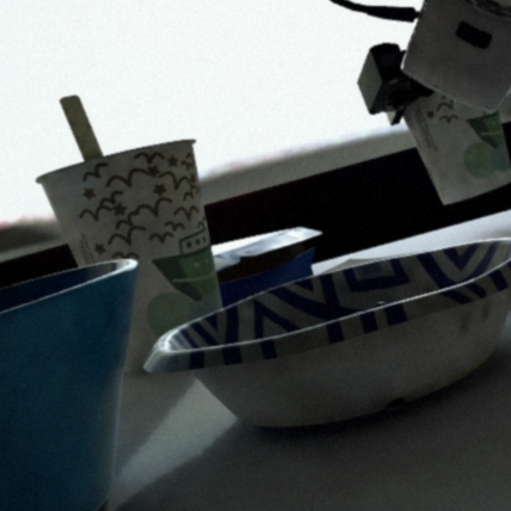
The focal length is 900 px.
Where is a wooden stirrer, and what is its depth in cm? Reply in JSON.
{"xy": [80, 123], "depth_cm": 44.5}
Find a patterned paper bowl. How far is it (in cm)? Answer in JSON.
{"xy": [396, 346], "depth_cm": 27.5}
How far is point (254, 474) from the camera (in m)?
0.266
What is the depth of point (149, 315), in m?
0.479
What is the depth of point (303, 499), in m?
0.235
